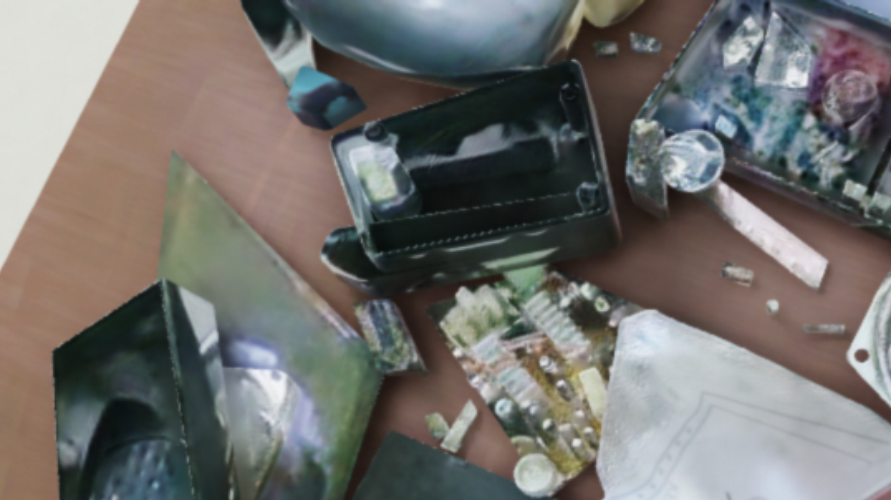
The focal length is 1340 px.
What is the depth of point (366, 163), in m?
0.561
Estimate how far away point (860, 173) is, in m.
0.536
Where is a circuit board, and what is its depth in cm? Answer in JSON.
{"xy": [517, 346], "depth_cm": 55.1}
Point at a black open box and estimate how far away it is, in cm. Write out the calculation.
Location: (522, 138)
Opposite edges: (349, 206), (604, 152)
Apparent size = sqrt((604 - 349)^2 + (206 - 152)^2) = 261 px
Real size: about 10.6 cm
Depth = focal length * real size / apparent size = 1340 * 10.6 / 261 = 54.4 cm
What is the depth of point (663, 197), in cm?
53.2
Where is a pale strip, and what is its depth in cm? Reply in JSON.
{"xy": [772, 232], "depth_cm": 53.9}
